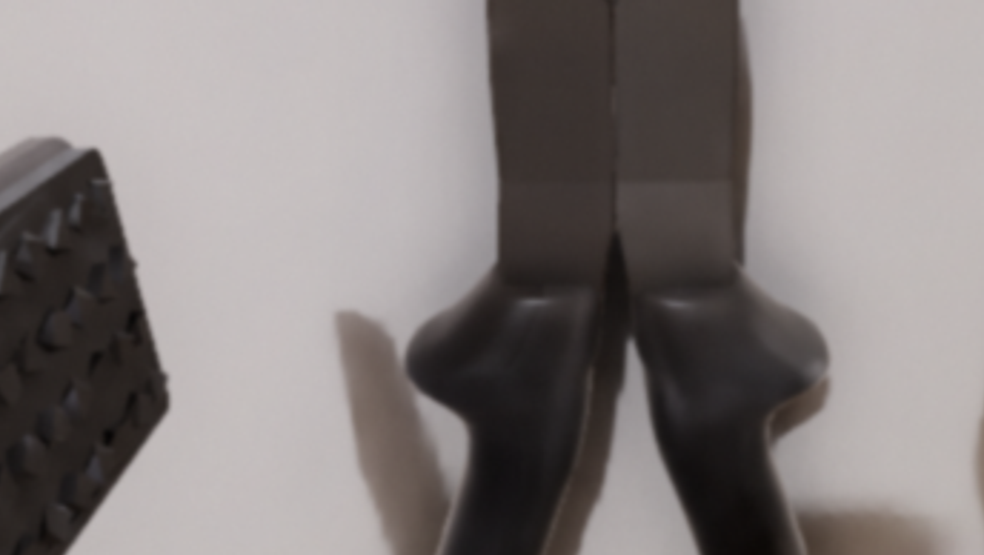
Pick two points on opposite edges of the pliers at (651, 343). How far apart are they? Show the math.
Physical size: about 5.3 cm
Opposite edges: (403, 356), (823, 335)
Size in the image = sqrt((823 - 403)^2 + (356 - 335)^2) = 421 px
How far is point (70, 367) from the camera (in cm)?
7.9
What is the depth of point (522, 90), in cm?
11.0
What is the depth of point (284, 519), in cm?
16.1
